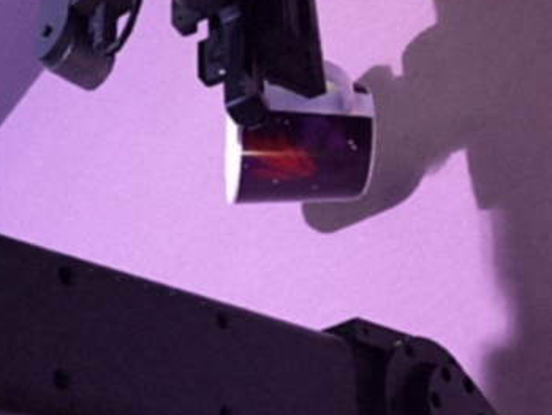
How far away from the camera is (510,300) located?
0.507 metres

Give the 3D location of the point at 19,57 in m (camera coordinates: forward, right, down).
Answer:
(1.125, -0.300, -0.176)

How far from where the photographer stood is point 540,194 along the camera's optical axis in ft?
1.703

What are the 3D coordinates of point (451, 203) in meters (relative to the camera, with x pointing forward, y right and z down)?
(0.559, 0.096, -0.002)

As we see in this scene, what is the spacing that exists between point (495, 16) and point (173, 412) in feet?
1.265

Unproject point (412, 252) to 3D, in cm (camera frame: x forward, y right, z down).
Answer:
(56.5, 7.5, 2.5)

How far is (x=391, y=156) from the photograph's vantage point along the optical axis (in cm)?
60.8

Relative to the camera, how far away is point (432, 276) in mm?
548

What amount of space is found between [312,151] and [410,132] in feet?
0.285

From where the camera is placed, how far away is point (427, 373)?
1.189 feet

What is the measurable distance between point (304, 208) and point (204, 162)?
13.3 centimetres

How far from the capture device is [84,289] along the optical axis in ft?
0.902

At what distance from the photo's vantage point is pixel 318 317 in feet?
1.962

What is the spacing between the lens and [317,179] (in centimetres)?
55.3

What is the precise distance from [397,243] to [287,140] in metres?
0.092

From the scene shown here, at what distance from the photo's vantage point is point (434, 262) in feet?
1.808
